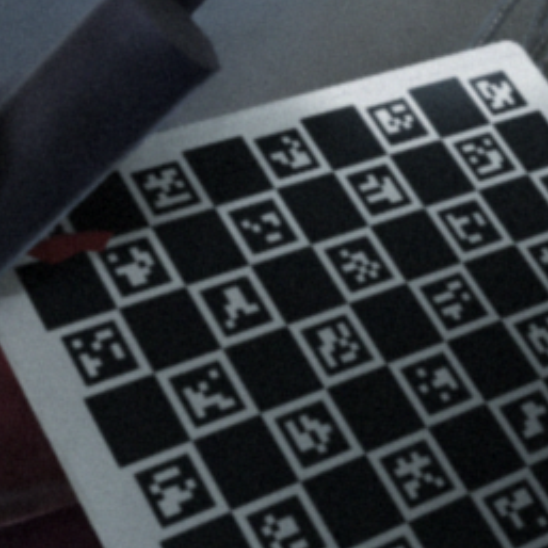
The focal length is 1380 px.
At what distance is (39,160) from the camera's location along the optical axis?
30.4 cm

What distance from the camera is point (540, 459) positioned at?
361 mm

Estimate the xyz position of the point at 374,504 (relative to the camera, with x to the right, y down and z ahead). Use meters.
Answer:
(0.025, 0.057, 0.339)

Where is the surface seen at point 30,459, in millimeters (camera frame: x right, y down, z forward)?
(-72, 55, 405)

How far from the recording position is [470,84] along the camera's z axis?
0.43 m

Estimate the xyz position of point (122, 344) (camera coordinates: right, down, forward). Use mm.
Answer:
(-38, 18, 343)

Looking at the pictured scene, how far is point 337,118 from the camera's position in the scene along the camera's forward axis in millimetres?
409

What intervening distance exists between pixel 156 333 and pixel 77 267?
27 mm

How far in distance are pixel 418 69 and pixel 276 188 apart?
0.07m

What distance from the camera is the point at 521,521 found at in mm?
348

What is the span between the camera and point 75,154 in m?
0.30

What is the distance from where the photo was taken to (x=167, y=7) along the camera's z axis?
30.8cm

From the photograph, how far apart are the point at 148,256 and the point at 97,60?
0.252 ft

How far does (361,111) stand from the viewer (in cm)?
41.3

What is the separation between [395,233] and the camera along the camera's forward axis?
39.0 centimetres

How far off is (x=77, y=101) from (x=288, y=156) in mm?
107
